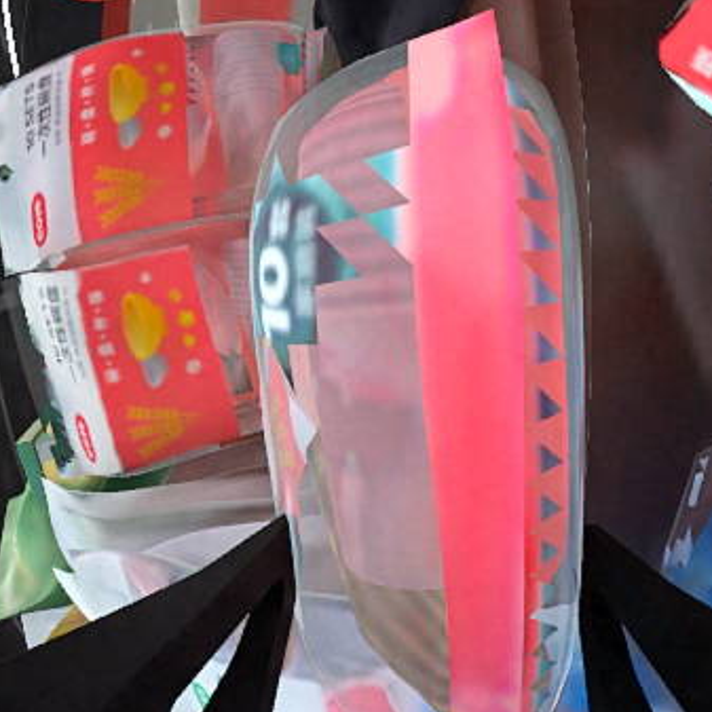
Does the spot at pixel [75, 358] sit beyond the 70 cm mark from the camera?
No.
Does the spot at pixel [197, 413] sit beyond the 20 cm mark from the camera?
Yes.
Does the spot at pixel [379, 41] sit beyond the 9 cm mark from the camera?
Yes.
